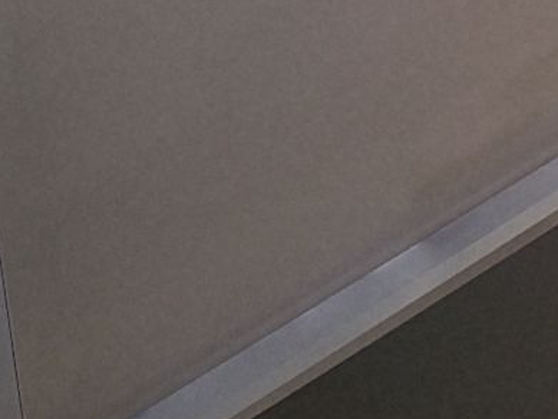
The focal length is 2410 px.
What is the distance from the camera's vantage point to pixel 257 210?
150.5cm

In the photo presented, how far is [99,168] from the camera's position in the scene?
137.8 cm

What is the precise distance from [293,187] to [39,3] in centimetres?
30.2

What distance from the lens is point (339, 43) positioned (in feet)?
4.780

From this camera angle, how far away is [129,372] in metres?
1.520

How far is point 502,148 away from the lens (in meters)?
1.653

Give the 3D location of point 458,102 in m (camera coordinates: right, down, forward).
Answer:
(0.118, -0.070, 1.582)

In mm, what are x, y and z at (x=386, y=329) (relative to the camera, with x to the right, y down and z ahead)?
(75, 84, 1695)

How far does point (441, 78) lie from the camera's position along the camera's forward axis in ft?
5.090

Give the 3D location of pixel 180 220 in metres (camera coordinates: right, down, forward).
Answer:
(-0.060, 0.006, 1.458)

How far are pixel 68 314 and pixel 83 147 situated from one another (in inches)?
5.14

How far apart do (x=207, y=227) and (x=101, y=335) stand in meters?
0.092

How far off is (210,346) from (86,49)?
1.030 ft

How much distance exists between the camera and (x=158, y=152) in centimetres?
140.5

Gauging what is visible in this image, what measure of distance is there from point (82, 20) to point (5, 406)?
1.012ft

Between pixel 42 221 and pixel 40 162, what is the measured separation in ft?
0.151

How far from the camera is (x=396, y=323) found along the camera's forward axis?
5.574 ft

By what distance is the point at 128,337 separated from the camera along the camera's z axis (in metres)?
1.497
